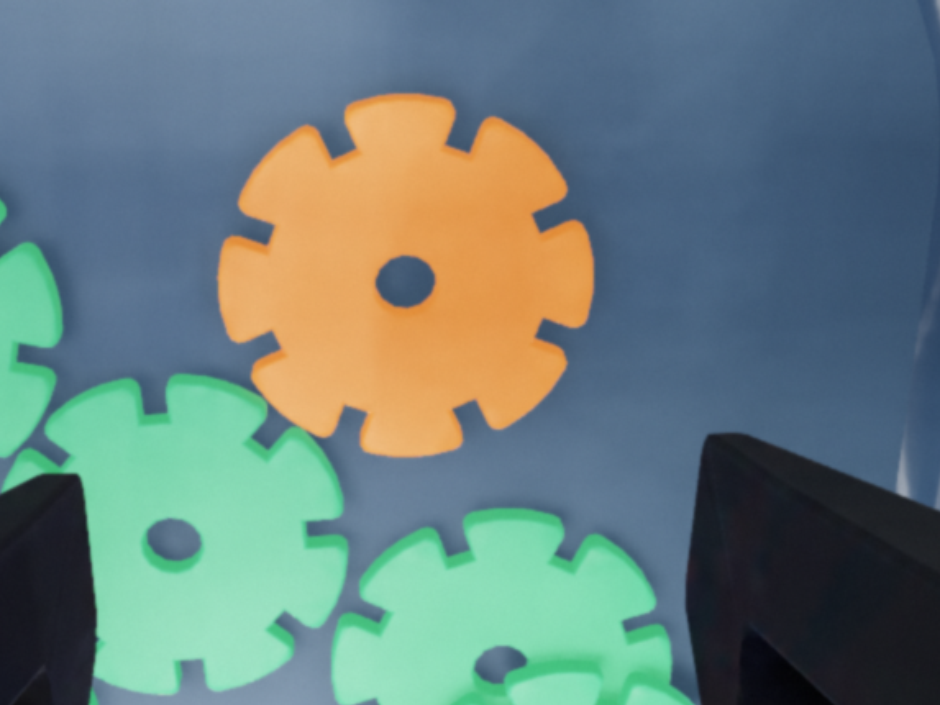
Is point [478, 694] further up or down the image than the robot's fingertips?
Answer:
down
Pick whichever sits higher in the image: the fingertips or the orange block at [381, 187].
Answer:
the orange block at [381, 187]
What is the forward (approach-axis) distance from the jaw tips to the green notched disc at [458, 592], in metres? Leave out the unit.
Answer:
0.03
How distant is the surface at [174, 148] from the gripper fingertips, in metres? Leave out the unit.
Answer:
0.04
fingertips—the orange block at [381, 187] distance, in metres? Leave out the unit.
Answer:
0.04
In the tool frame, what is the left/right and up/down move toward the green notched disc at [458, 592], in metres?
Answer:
right: 0.01; down: 0.03
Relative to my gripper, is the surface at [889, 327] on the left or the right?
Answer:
right
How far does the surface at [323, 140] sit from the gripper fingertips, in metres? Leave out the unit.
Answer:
0.04
